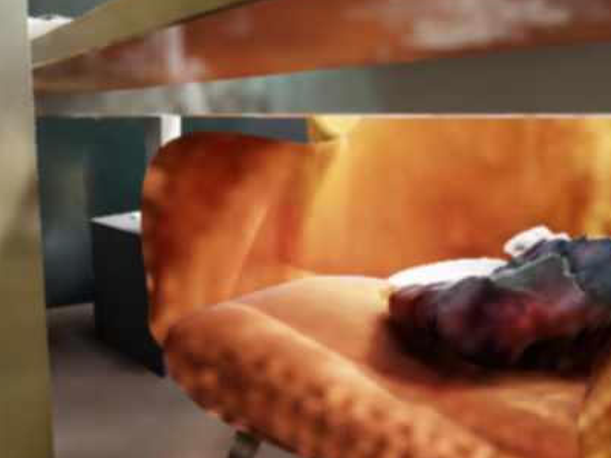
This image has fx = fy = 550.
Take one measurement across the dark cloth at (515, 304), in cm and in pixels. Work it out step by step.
Actual size: about 12.5 cm
Endpoints: (515, 257), (515, 369)
Apparent size = 369 - 257 = 112 px
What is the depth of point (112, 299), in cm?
158.7
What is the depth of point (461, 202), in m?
0.93
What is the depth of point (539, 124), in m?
0.87
